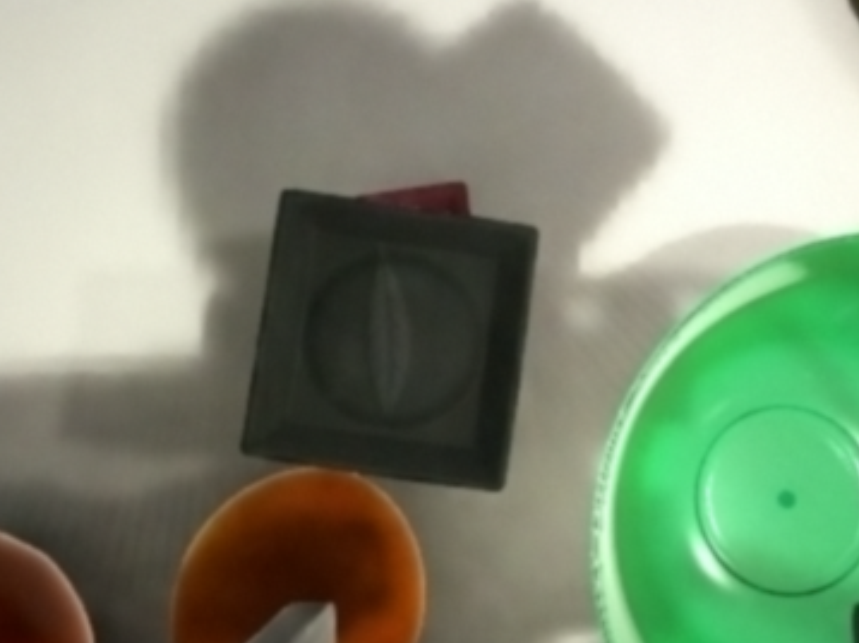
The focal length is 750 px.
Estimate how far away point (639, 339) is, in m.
0.263
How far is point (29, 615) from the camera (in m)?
0.205
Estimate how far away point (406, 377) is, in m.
0.155
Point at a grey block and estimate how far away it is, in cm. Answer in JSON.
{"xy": [377, 315], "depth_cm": 15.5}
